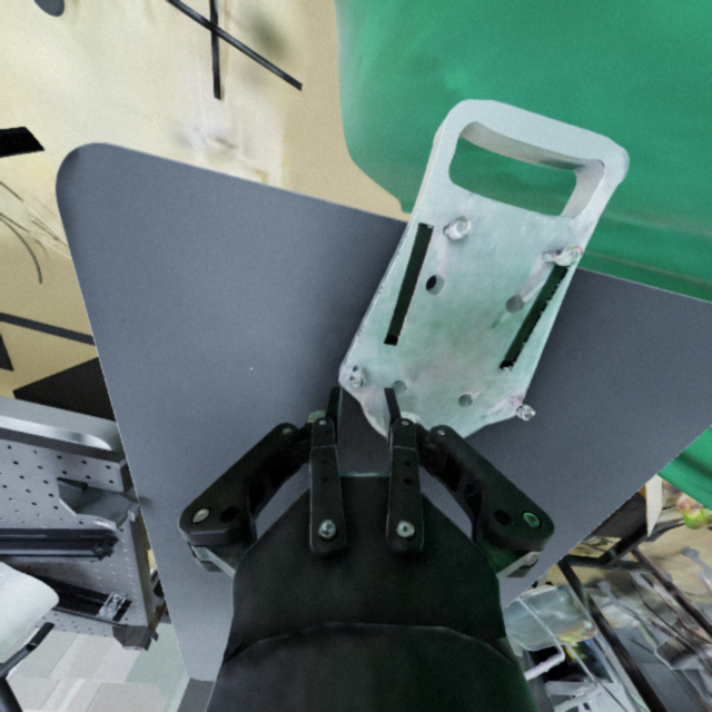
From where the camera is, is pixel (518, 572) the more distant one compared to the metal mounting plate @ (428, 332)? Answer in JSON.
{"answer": false}

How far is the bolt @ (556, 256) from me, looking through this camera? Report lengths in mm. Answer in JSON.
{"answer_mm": 157}

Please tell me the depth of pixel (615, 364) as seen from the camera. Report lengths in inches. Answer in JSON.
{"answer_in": 9.2}

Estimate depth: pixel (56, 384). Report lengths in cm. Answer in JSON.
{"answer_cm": 77.4}

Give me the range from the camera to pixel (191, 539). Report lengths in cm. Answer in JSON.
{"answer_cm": 7.8}

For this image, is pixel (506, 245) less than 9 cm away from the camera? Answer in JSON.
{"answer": false}

